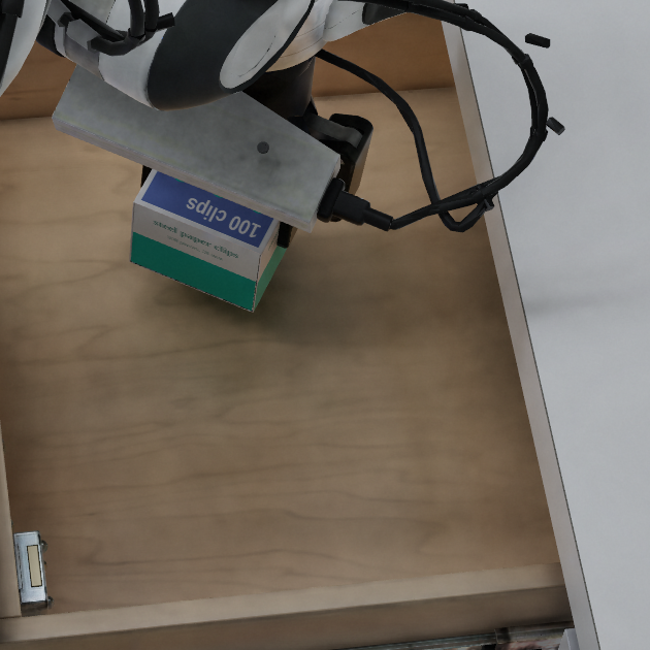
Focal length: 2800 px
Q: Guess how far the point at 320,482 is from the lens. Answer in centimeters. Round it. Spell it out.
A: one hundred forty-nine centimetres
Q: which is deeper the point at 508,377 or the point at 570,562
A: the point at 508,377
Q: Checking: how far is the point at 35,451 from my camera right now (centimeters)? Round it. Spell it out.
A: one hundred forty-nine centimetres
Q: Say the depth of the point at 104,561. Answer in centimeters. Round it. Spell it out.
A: one hundred forty-six centimetres
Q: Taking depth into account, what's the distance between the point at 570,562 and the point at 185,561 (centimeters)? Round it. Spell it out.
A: twenty-three centimetres
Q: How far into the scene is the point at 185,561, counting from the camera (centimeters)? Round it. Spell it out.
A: one hundred forty-six centimetres
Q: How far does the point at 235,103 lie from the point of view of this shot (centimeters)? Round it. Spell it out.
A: one hundred thirty-two centimetres
